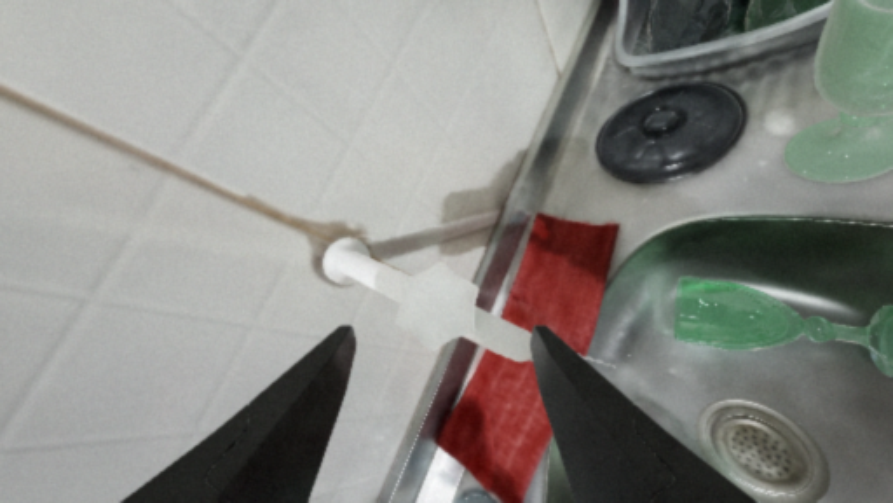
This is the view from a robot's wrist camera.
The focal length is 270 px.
> Robot: what's my move to the grey drying rack @ (783, 32) in my own frame, on all axes (inches)? Reply in plain English.
Along the gripper's own axes, the grey drying rack @ (783, 32) is offset from the fingertips by 13.1 inches right, 5.4 inches up and 10.4 inches forward.
> The spot at pixel (102, 330) — how far ahead of the fingertips along the approach axis (inches)? Reply in plain English.
Along the gripper's pointing direction, the spot at pixel (102, 330) lies ahead of the fingertips by 1.1 inches.
> fingertips to the green goblet @ (742, 316), forward component along the gripper's pointing direction only (inches)? Reply in plain English.
Counting only the direction the gripper points, the green goblet @ (742, 316) is ahead of the jaw tips by 5.4 inches.
> which way to nudge the arm for the white wall tap @ (354, 266), left or right
Reply in plain English.
The lateral correction needed for the white wall tap @ (354, 266) is to the left.
